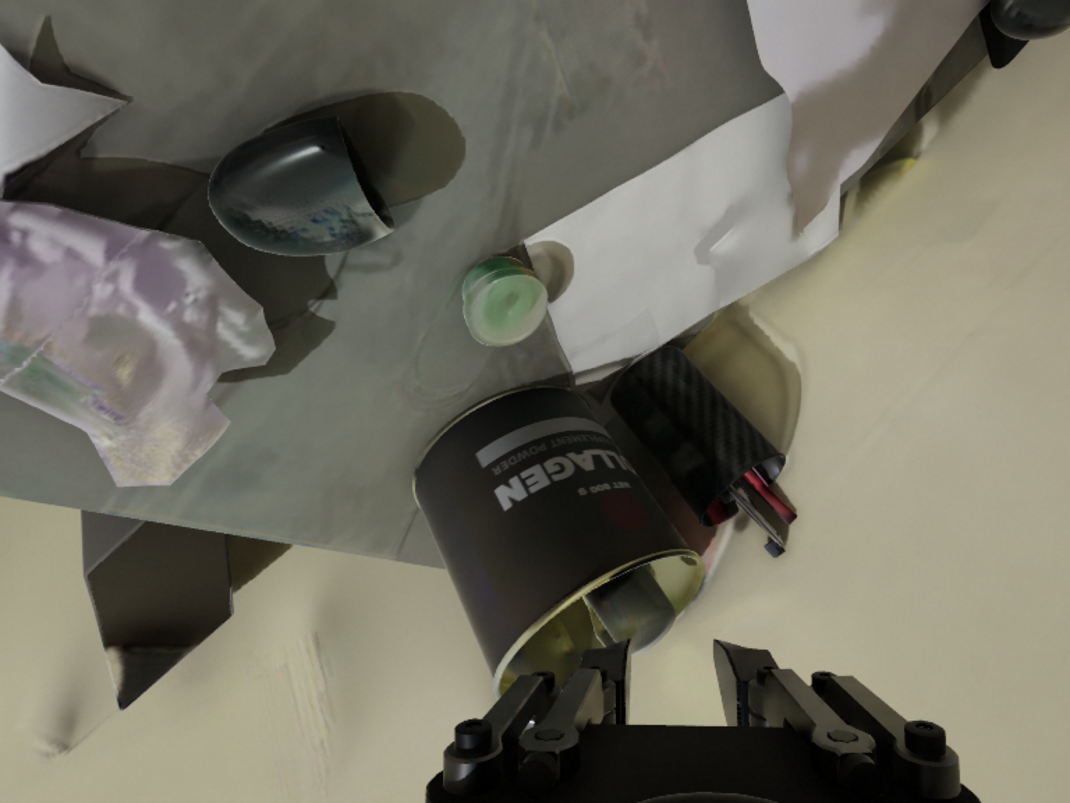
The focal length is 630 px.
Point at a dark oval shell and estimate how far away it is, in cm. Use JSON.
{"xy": [272, 183], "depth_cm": 20.9}
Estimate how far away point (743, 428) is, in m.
0.39
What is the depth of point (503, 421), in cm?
36.7
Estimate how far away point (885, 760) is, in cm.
11.7
